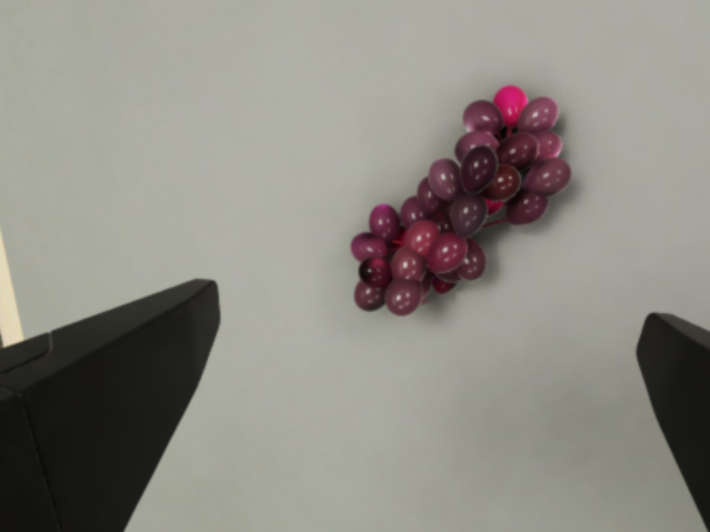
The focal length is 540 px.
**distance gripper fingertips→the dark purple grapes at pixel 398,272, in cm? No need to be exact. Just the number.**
15

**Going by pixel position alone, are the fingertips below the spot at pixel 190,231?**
yes

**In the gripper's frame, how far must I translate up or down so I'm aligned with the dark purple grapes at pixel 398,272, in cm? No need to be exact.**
6 down

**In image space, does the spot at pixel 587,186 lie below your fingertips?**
no

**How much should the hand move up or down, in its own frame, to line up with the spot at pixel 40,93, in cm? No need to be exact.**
1 up

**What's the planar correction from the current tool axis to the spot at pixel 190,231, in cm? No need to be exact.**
14 left; 7 down

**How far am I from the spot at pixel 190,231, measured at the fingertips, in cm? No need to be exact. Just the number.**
27

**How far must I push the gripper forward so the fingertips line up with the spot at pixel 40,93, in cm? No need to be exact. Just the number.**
29

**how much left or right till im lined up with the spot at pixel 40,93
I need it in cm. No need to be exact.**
26 left

